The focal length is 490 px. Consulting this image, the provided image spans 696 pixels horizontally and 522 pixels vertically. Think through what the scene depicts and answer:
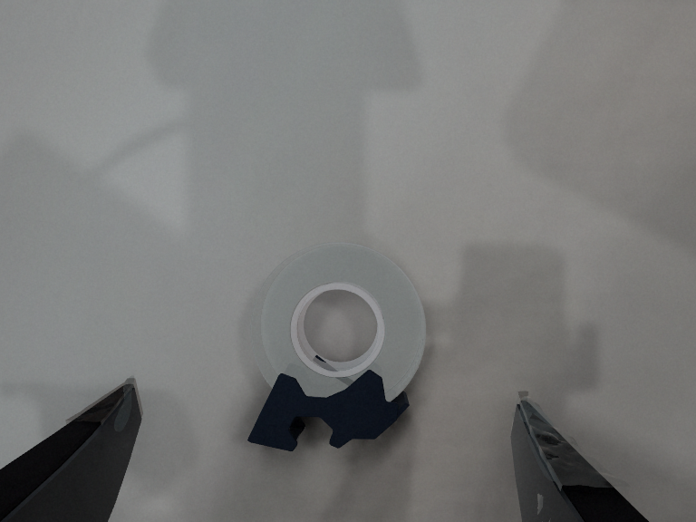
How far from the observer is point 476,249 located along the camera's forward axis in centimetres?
14.9

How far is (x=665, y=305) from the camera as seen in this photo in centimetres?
14.7

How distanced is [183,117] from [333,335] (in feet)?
0.269

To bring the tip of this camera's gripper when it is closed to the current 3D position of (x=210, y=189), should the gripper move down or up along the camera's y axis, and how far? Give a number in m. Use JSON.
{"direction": "up", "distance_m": 0.056}

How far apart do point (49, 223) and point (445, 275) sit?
0.409 feet

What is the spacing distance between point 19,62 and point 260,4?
7.8 centimetres

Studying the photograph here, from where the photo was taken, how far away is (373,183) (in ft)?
0.492

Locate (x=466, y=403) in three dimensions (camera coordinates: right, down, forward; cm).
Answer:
(3.6, 4.3, 15.0)

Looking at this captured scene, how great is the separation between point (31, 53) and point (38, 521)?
139mm

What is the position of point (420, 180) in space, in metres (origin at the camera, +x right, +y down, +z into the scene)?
(0.022, -0.024, 0.149)

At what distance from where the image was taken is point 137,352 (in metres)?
0.154

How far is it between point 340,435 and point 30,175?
125 millimetres

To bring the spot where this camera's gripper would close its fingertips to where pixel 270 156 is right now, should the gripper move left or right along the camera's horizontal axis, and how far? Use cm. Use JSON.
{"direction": "left", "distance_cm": 1.9}

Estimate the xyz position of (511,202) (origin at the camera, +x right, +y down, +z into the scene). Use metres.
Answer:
(0.049, -0.018, 0.148)

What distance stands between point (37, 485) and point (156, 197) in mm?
93

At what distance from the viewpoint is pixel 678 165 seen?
146mm

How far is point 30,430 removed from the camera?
0.157 m

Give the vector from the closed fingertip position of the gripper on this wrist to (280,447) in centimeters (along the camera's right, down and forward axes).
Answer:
(-1.4, 1.7, 2.5)

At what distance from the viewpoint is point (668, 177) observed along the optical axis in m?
0.146

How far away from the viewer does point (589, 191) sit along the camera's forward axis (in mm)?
147

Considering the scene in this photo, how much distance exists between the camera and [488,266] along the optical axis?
0.149m

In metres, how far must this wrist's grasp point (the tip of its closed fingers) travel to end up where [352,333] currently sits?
0.044
